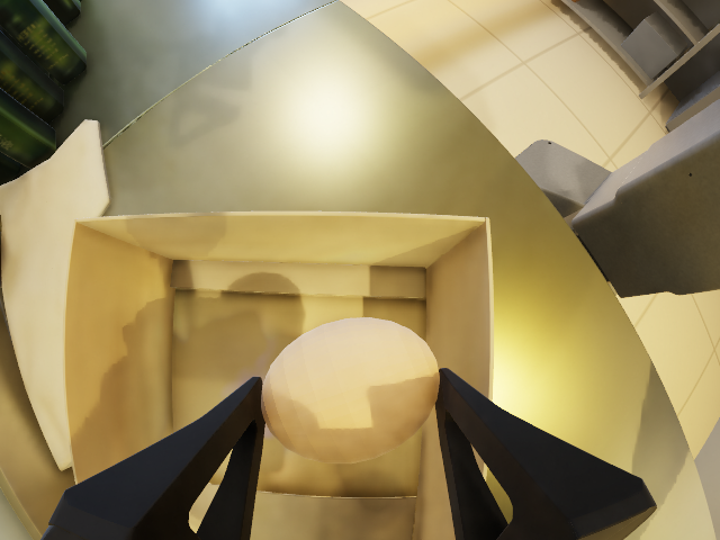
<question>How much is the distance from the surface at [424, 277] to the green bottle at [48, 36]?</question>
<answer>Around 52.2 cm.</answer>
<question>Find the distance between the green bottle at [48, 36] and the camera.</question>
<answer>Around 23.6 cm.</answer>
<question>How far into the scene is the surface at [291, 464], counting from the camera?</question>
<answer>Around 24.1 cm.</answer>
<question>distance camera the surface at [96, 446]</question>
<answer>Around 14.6 cm.</answer>
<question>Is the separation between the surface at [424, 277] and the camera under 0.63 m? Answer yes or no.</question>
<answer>Yes.</answer>
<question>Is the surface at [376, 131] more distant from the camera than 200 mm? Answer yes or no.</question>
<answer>Yes.</answer>
